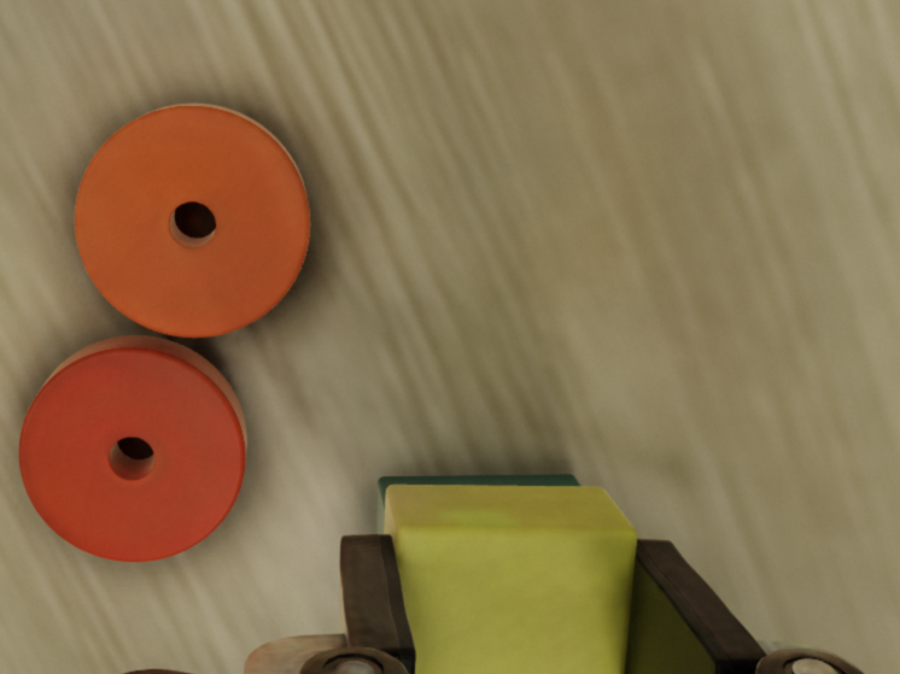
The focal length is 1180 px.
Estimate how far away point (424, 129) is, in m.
0.189
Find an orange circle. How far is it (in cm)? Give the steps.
Pixel: (116, 259)
Edges: (75, 220), (309, 220)
Apparent size = 309 - 75 = 234 px
Actual size: about 3.6 cm
Depth = focal length * actual size / apparent size = 1180 * 3.6 / 234 = 18.2 cm
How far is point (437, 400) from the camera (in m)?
0.200
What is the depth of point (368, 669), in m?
0.120
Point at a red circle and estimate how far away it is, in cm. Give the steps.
Pixel: (165, 400)
Edges: (19, 448), (246, 448)
Apparent size = 246 - 19 = 227 px
Actual size: about 3.6 cm
Depth = focal length * actual size / apparent size = 1180 * 3.6 / 227 = 18.7 cm
